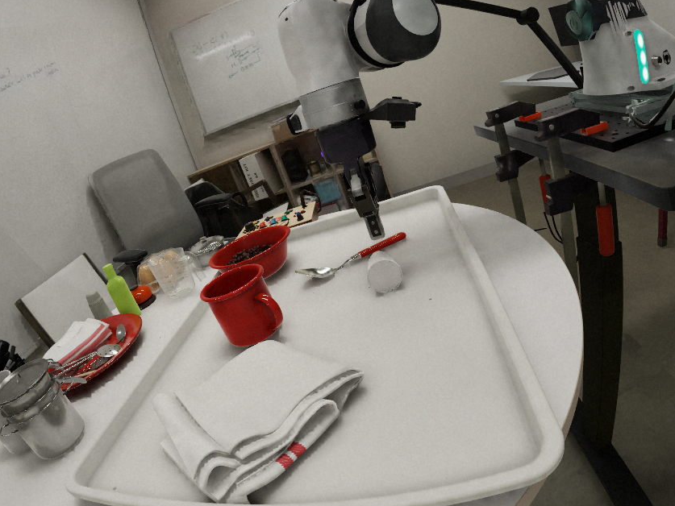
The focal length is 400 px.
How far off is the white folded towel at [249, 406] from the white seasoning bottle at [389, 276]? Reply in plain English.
The distance is about 0.245 meters.

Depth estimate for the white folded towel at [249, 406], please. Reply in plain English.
About 0.354 meters from the camera.

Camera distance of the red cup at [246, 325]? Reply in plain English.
The red cup at [246, 325] sits about 0.494 meters away.

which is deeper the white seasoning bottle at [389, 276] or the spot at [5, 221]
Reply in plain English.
The spot at [5, 221] is more distant.

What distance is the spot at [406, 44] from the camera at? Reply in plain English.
The camera is 0.415 meters from the spot at [406, 44].

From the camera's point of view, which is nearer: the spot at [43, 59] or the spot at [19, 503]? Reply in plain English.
The spot at [19, 503] is closest.

